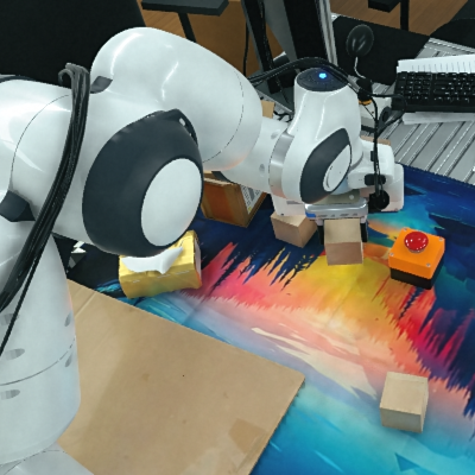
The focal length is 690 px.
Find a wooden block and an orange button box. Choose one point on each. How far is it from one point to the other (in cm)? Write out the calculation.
Wooden block: pixel (400, 405), depth ≈ 96.1 cm
Orange button box: pixel (417, 249), depth ≈ 111.6 cm
Offset across the image ≈ 21.6 cm
Depth offset = 111.6 − 96.1 = 15.5 cm
Total distance = √(offset across the image² + depth offset²) = √(21.6² + 15.5²) = 26.6 cm
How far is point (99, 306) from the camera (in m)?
1.197
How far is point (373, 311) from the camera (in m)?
1.139
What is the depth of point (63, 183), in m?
0.469
